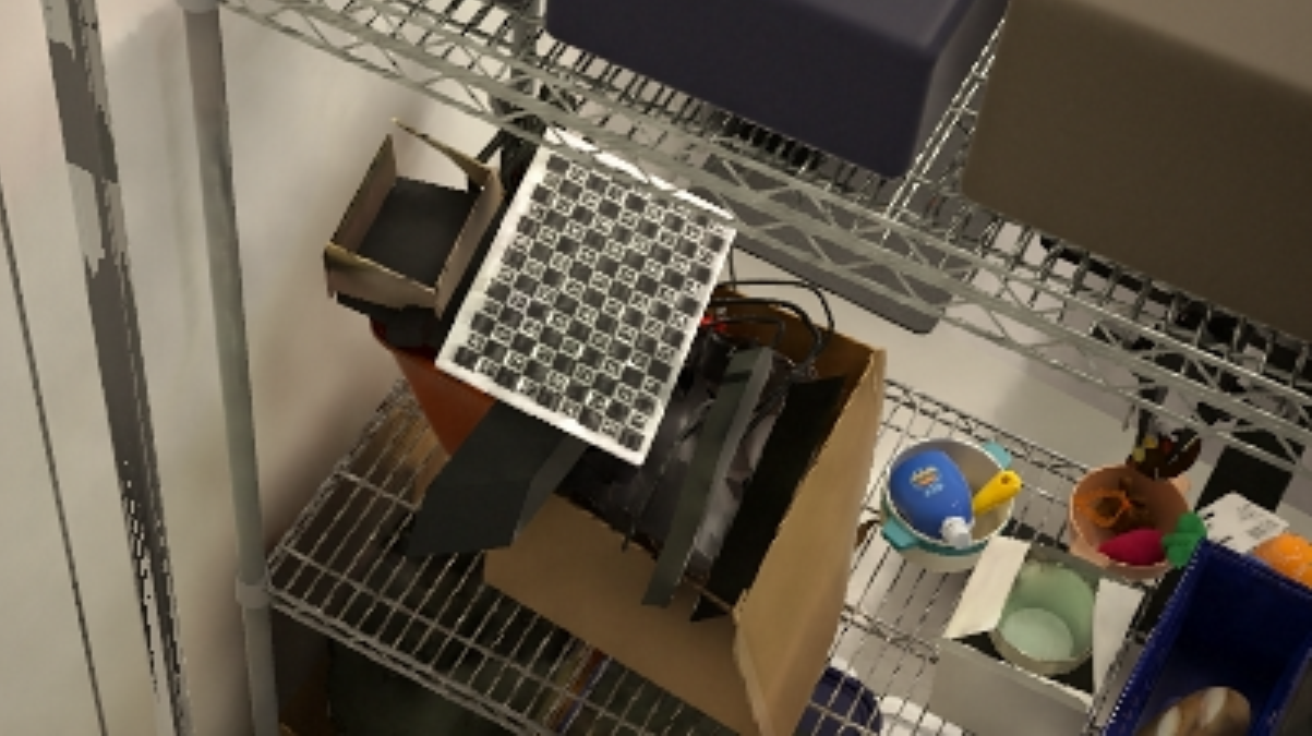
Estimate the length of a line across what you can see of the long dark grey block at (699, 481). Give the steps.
True span ≈ 24.7 cm
Edge pixels: (647, 604), (758, 346)
Span in pixels = √((758 - 647)² + (604 - 346)²) = 281 px
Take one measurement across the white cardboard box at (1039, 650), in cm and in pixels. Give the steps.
True span ≈ 13.8 cm
Edge pixels: (955, 614), (1105, 678)
Span in pixels = √((1105 - 955)² + (678 - 614)²) = 163 px
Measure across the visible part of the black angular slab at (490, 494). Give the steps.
True span ≈ 8.8 cm
Edge pixels: (448, 461), (527, 523)
Span in pixels = √((527 - 448)² + (523 - 461)²) = 100 px
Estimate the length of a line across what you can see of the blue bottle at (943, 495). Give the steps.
True span ≈ 6.9 cm
Edge pixels: (910, 523), (964, 479)
Span in pixels = √((964 - 910)² + (523 - 479)²) = 70 px
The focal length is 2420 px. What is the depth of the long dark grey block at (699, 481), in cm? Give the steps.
Distance from the camera = focal length × true span / span in pixels = 2420 × 24.7 / 281 = 212.7 cm
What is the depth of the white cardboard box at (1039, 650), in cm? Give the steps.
Distance from the camera = focal length × true span / span in pixels = 2420 × 13.8 / 163 = 204.9 cm
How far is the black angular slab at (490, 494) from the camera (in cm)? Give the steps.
Distance from the camera = focal length × true span / span in pixels = 2420 × 8.8 / 100 = 213.0 cm
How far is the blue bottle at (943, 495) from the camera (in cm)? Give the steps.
Distance from the camera = focal length × true span / span in pixels = 2420 × 6.9 / 70 = 238.5 cm
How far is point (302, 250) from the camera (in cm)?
227.3
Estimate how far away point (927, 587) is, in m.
3.186
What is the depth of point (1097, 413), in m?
3.369
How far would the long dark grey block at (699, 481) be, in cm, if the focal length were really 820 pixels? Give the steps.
Distance from the camera = focal length × true span / span in pixels = 820 × 24.7 / 281 = 72.1 cm
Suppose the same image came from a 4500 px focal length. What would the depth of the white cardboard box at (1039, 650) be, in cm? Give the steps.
Distance from the camera = focal length × true span / span in pixels = 4500 × 13.8 / 163 = 381.0 cm
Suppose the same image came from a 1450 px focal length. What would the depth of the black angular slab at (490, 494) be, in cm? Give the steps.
Distance from the camera = focal length × true span / span in pixels = 1450 × 8.8 / 100 = 127.6 cm
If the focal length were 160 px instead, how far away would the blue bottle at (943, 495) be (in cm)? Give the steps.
Distance from the camera = focal length × true span / span in pixels = 160 × 6.9 / 70 = 15.8 cm
